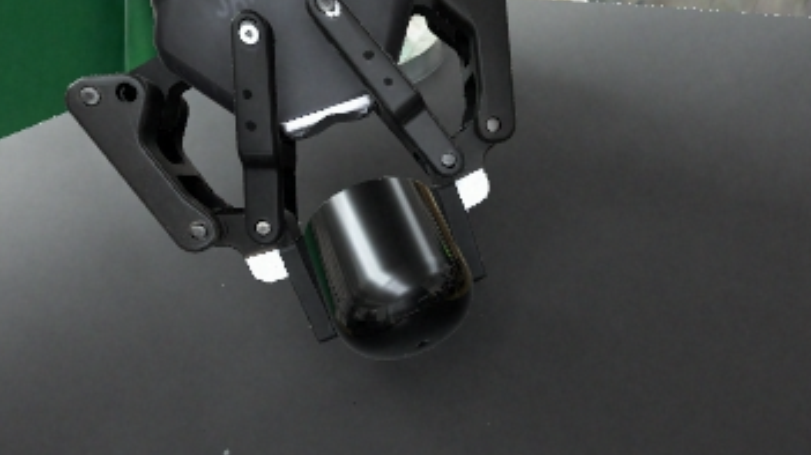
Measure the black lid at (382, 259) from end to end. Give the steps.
Physical size ≈ 6.2 cm
Edge pixels: (346, 188), (427, 349)
Size in pixels = √((427 - 346)² + (349 - 188)²) = 180 px
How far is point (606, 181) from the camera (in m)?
0.23
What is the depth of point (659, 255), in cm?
18.8
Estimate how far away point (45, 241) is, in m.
0.30
